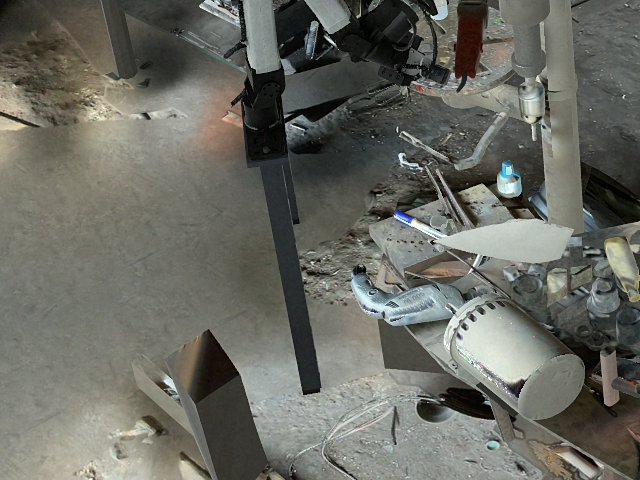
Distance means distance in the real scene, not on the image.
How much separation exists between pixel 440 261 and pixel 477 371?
0.565 metres

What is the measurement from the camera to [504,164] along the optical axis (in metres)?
4.870

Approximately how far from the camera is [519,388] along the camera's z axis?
13.558 ft

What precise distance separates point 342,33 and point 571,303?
688 mm

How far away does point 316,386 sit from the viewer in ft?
15.973

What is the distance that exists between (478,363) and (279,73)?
25.97 inches

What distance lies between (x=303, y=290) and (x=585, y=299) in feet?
1.998

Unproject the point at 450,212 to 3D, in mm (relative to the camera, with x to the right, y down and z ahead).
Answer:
(277, -58, 4833)

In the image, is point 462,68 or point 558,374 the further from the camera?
point 462,68

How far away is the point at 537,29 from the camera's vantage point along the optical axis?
400.5 cm

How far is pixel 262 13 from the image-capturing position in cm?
419.9

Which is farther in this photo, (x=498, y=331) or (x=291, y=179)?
(x=291, y=179)

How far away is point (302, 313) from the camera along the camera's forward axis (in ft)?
15.483

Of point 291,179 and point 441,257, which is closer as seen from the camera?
point 441,257

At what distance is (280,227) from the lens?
4.553 m

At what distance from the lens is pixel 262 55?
4258 mm

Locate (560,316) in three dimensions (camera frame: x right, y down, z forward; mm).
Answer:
(464, 148, 4392)

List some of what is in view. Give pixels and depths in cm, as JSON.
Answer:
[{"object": "red angle grinder", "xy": [468, 53], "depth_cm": 443.7}, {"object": "off-white motor housing", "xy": [483, 328], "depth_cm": 421.7}, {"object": "blue-grey power drill", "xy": [375, 306], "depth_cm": 444.2}]
